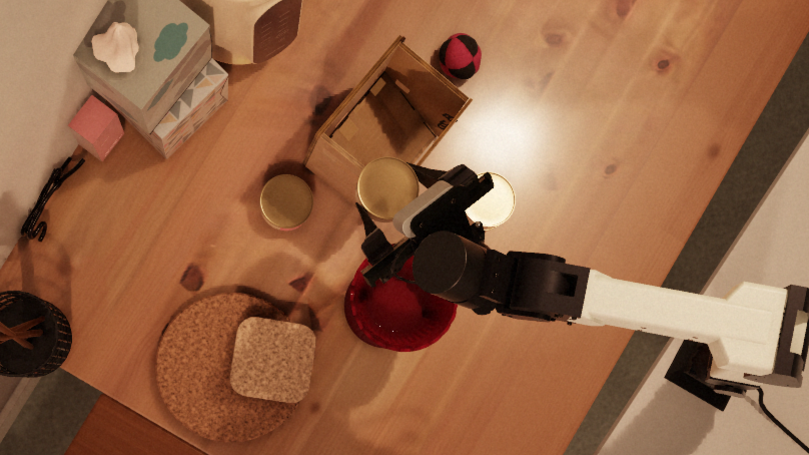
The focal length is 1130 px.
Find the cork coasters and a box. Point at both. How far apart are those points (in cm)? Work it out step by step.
Cork coasters: pixel (267, 343), depth ~ 140.9 cm
Box: pixel (417, 98), depth ~ 141.3 cm
Gap across the image ~ 35.9 cm
Depth gap = 141.3 - 140.9 = 0.4 cm
Straight-line distance = sqrt(gap across the image**2 + depth gap**2) = sqrt(35.9**2 + 0.4**2) = 35.9 cm
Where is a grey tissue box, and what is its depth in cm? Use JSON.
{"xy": [141, 27], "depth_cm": 118.8}
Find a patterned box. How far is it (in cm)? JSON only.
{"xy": [190, 112], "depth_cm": 132.4}
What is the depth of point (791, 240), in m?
1.53
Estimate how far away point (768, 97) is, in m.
1.55
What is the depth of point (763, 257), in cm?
153.0
